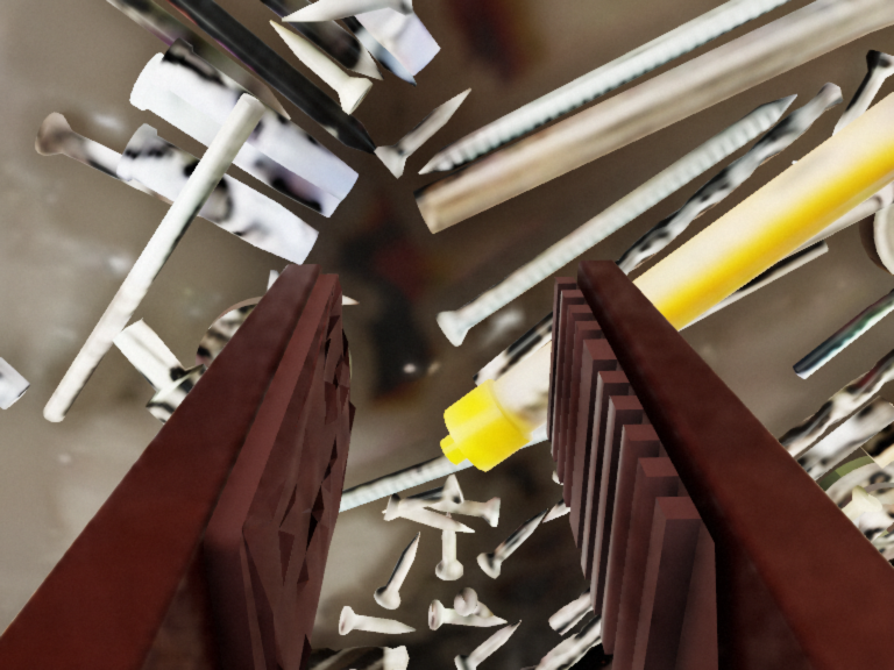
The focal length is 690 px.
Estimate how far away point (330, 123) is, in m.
0.120
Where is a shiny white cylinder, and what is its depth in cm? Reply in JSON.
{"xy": [204, 123], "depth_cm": 11.5}
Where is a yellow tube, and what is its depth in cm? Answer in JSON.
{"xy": [814, 195], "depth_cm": 11.6}
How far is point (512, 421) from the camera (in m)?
0.132
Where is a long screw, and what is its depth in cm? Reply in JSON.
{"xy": [561, 252], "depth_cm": 13.1}
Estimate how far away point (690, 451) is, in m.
0.044
